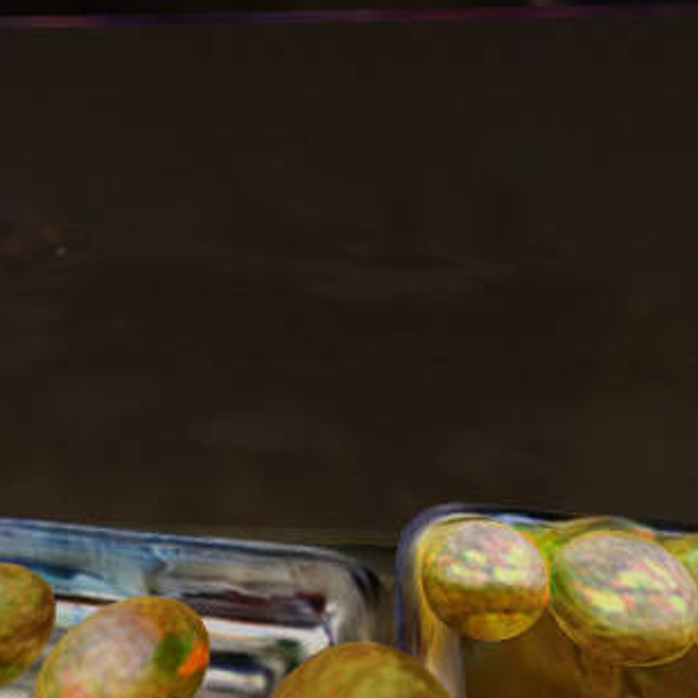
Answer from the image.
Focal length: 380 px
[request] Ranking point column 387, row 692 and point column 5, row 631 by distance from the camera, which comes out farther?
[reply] point column 5, row 631
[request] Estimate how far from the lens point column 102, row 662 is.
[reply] 11.0 cm
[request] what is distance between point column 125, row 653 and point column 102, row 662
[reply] 0.7 cm
